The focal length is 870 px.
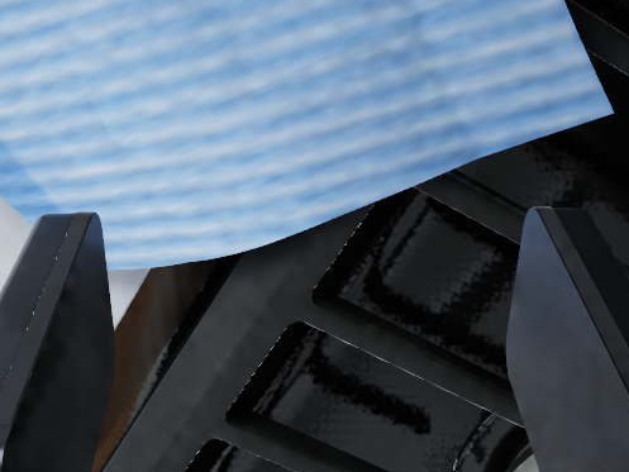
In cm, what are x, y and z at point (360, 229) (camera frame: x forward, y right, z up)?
(28.7, 1.5, 0.2)

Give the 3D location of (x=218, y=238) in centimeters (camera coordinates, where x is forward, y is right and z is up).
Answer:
(23.1, -2.6, -0.1)

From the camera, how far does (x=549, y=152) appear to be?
291 millimetres

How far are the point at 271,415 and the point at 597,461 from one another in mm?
282

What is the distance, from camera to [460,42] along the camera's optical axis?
0.197 meters

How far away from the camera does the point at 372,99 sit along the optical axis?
20.4cm

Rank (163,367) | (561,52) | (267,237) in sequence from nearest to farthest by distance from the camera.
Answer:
(561,52)
(267,237)
(163,367)

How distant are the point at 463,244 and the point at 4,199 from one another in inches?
6.10

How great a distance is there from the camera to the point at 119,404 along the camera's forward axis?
35.5 centimetres

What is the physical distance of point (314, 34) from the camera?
0.655 feet

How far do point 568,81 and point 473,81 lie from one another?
2.1 centimetres

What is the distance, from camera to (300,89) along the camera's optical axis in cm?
20.5

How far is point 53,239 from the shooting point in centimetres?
8.3

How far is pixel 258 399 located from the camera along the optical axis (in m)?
0.336

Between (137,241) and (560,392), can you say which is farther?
(137,241)

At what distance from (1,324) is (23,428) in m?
0.011

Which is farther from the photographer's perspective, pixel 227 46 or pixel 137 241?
pixel 137 241
